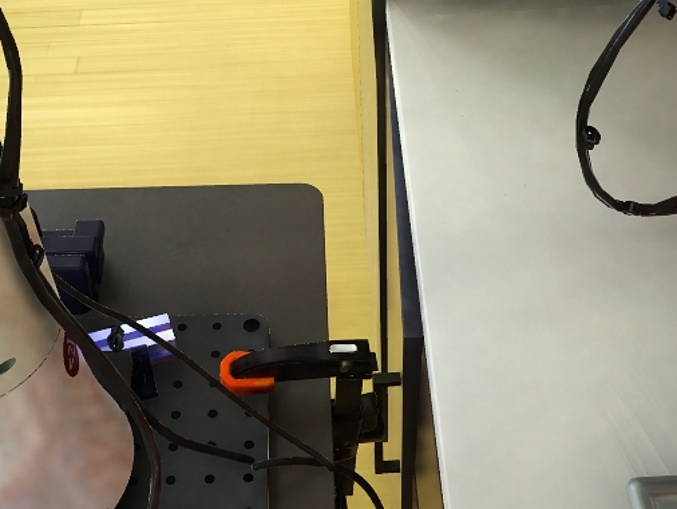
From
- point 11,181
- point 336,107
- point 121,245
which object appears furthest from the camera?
point 336,107

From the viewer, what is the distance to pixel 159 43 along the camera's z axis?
243.8 cm

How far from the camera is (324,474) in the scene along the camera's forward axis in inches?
29.67

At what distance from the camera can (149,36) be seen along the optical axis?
2456mm

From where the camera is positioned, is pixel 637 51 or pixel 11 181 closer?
pixel 11 181

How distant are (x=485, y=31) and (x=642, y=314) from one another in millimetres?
339

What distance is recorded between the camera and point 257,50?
2409 millimetres

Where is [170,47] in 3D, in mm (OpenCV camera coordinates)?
(-366, -450, 2427)

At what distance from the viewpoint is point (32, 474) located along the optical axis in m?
0.628

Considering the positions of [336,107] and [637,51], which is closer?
[637,51]

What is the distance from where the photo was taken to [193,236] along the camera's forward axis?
0.899m

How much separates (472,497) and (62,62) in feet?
6.314

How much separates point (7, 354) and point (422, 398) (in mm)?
364

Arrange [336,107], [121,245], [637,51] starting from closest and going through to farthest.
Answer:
[121,245] → [637,51] → [336,107]

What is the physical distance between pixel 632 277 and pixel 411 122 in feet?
0.759

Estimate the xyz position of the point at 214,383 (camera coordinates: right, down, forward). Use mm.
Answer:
(-81, 84, 734)

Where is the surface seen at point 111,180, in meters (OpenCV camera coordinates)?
(-0.437, -0.143, 2.155)

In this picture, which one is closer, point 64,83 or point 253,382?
point 253,382

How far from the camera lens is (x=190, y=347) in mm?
809

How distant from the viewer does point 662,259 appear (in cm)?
82.2

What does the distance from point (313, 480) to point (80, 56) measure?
1.845 m

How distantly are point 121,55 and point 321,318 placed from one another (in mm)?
1705

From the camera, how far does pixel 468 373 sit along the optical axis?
29.93 inches
